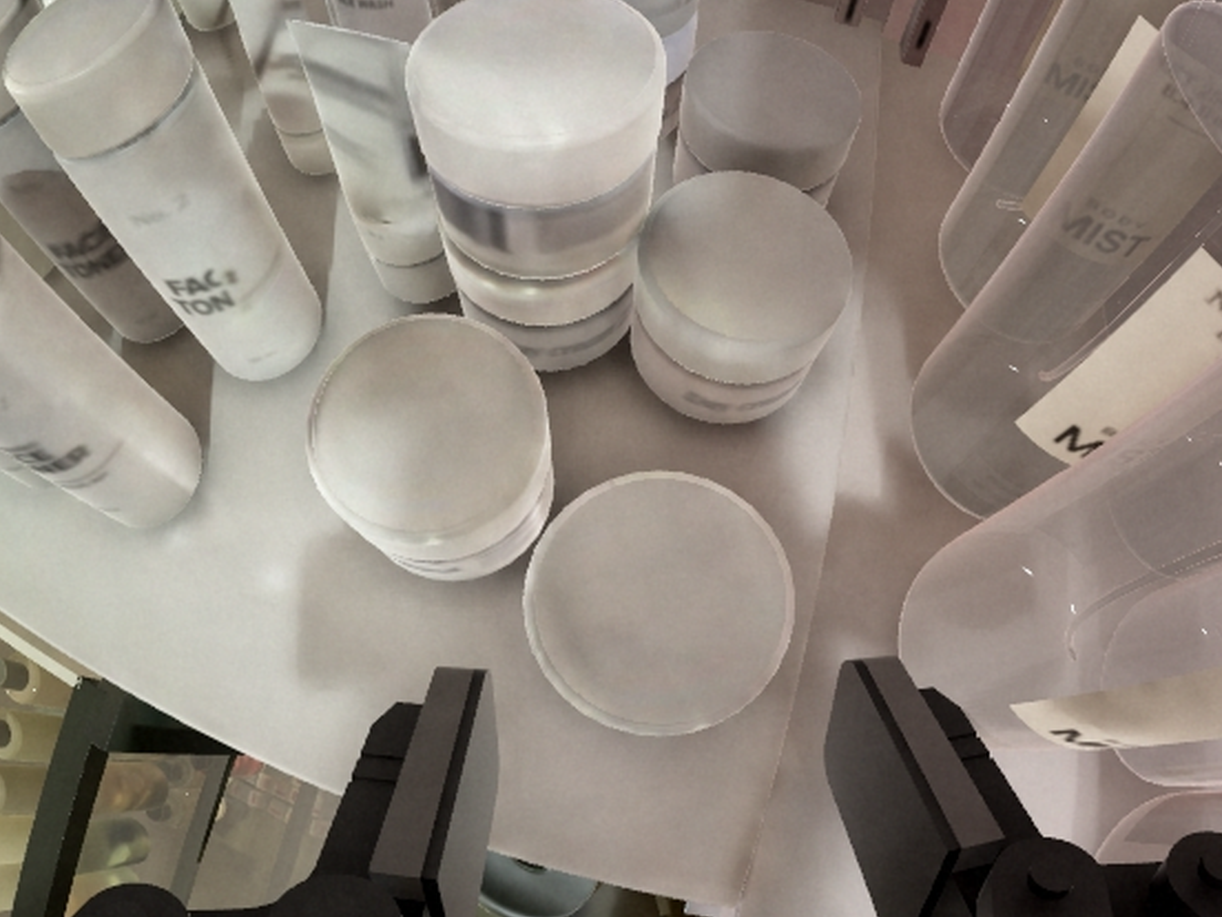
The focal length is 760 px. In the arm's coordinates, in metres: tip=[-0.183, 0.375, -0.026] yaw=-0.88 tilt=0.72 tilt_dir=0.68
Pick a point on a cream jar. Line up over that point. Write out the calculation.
Cream jar: pixel (647, 621)
Spot straight below the gripper: (639, 733)
Error right in the image ≈ -0.001 m
Error up in the image ≈ 0.019 m
Image right, in the arm's axes = (cos(yaw), sin(yaw)) = (cos(-0.88), sin(-0.88)) = (0.637, -0.771)
Image up, in the arm's axes = (-sin(yaw), cos(yaw)) = (0.771, 0.637)
Move = error right * image right + error up * image up = -0.001 * (0.637, -0.771) + 0.019 * (0.771, 0.637) = (0.014, 0.013) m
New position = tip + move = (-0.183, 0.375) + (0.014, 0.013) = (-0.169, 0.388) m
Distance to move = sqrt(0.014^2 + 0.013^2) = 0.019 m
Already lined up (within 0.02 m)? 0.019 < 0.02, so yes
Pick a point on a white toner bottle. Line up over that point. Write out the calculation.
White toner bottle: pixel (262, 315)
Spot straight below the gripper: (639, 733)
Error right in the image ≈ -0.085 m
Error up in the image ≈ 0.085 m
Image right, in the arm's axes = (cos(yaw), sin(yaw)) = (cos(-0.88), sin(-0.88)) = (0.637, -0.771)
Image up, in the arm's axes = (-sin(yaw), cos(yaw)) = (0.771, 0.637)
Move = error right * image right + error up * image up = -0.085 * (0.637, -0.771) + 0.085 * (0.771, 0.637) = (0.011, 0.120) m
New position = tip + move = (-0.183, 0.375) + (0.011, 0.120) = (-0.172, 0.495) m
Distance to move = sqrt(0.011^2 + 0.120^2) = 0.121 m
Already lined up (within 0.02 m)? 0.121 >= 0.02, so no
